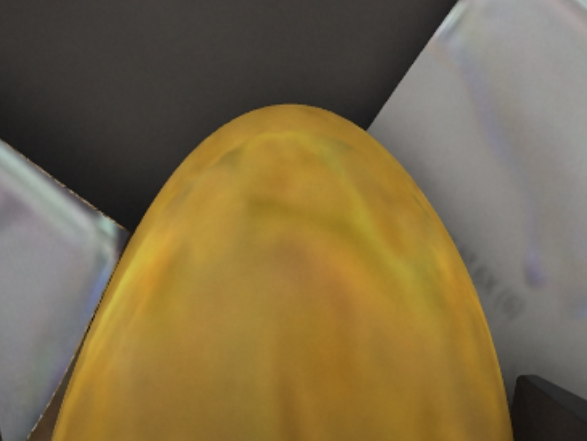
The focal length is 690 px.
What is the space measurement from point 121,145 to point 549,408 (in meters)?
0.097

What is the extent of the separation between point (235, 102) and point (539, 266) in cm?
7.0

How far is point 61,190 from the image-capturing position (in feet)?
0.361

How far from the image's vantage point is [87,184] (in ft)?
0.477

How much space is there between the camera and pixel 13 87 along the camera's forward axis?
0.148 m

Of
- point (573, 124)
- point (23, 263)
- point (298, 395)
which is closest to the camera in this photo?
point (298, 395)

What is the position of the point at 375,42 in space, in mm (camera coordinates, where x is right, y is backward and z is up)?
(17, -145, 37)

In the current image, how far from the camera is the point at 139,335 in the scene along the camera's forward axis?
9.5cm

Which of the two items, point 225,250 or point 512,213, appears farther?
point 512,213

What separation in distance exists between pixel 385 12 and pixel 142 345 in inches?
3.50

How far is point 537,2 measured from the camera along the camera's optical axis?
0.136m

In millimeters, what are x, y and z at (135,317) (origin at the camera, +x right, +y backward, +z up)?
(-22, -97, -14)

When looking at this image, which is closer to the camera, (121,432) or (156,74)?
(121,432)

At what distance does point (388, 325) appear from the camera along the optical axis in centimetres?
9.4

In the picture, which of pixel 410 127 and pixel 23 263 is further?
pixel 410 127

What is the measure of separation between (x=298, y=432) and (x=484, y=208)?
0.067m

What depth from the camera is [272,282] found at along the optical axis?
0.094m

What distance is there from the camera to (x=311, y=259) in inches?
3.73

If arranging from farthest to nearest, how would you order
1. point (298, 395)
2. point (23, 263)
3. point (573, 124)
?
point (573, 124)
point (23, 263)
point (298, 395)

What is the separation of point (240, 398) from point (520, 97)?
0.083 metres

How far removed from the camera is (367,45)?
0.475ft

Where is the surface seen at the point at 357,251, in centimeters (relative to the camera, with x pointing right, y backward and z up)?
(0.9, -9.7, -0.4)

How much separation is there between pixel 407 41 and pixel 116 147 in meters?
0.065
